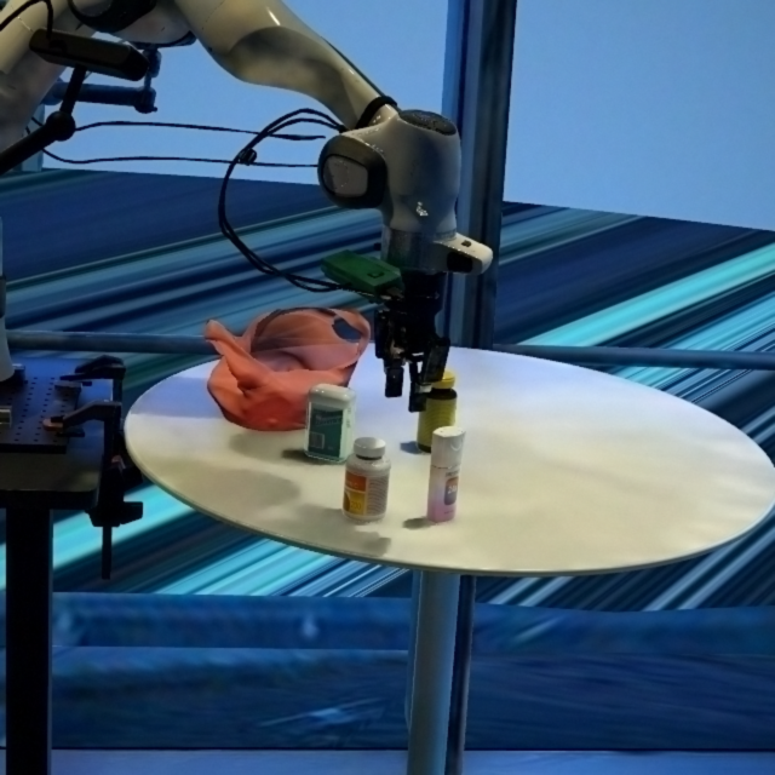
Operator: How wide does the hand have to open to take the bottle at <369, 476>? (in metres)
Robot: 0.06 m
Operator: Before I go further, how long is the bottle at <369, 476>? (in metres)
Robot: 0.08 m
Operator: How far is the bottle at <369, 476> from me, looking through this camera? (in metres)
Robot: 2.40 m
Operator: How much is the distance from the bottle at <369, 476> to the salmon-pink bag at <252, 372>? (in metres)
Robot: 0.34 m
